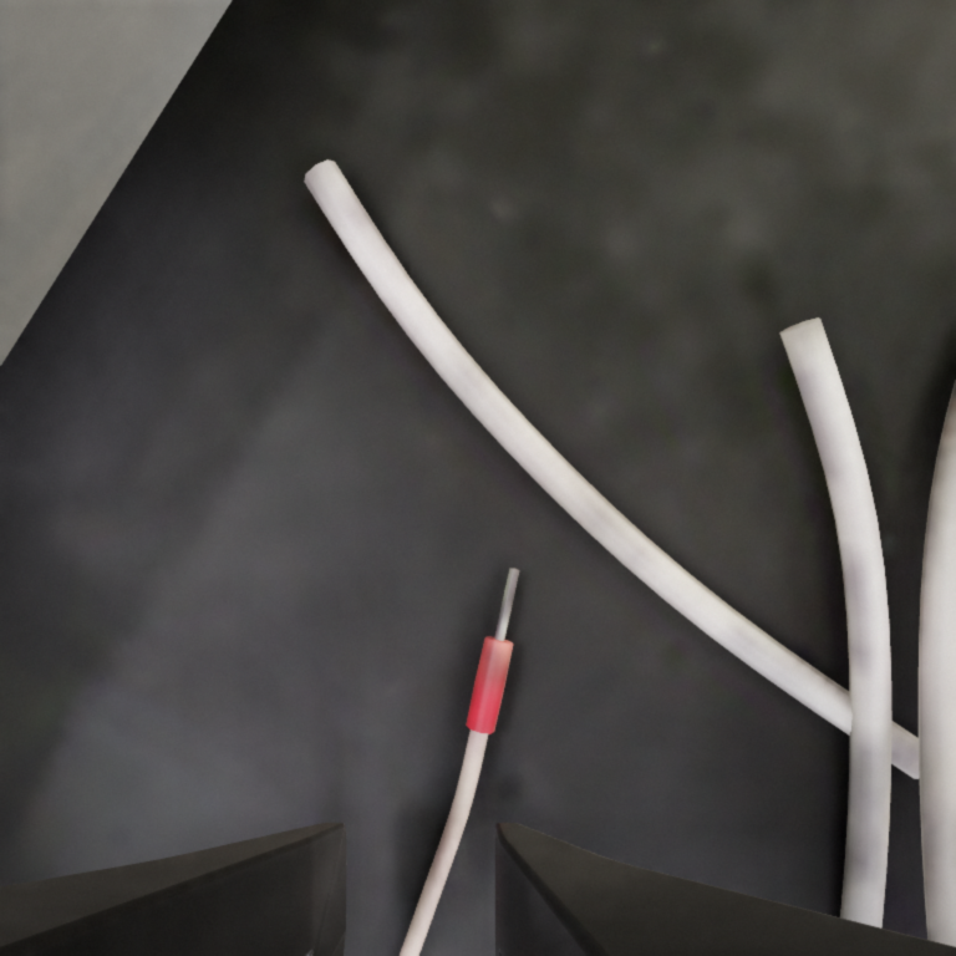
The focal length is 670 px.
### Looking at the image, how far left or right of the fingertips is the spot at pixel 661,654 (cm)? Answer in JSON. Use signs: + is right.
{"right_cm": 3.1}

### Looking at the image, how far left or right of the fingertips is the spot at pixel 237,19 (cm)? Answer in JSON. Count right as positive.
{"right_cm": -2.6}

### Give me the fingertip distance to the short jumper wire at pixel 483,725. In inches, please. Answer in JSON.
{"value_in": 0.7}

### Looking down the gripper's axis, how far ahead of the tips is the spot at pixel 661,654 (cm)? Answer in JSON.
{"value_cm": 1.1}

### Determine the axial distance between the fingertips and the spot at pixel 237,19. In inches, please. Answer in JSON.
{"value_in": 0.4}

